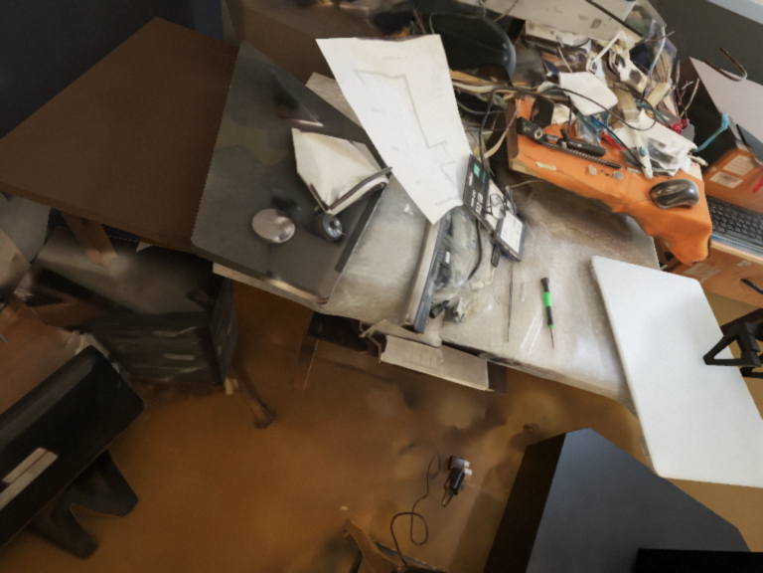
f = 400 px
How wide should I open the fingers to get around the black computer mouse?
About 54 millimetres
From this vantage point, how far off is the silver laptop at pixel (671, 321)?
About 709 millimetres
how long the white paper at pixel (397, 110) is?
About 309 millimetres
